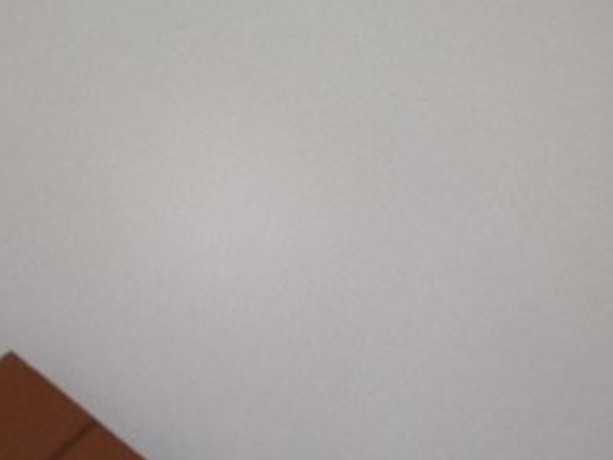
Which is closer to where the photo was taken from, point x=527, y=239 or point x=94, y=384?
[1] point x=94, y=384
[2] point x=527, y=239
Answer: [1]
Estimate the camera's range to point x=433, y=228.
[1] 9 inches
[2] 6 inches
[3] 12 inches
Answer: [1]
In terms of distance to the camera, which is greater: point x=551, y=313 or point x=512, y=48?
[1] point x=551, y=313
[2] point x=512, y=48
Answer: [2]
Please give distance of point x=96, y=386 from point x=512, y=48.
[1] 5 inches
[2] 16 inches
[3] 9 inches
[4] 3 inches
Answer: [1]
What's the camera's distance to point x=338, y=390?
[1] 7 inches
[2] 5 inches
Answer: [1]
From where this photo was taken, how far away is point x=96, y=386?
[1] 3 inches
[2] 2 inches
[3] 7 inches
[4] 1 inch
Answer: [3]
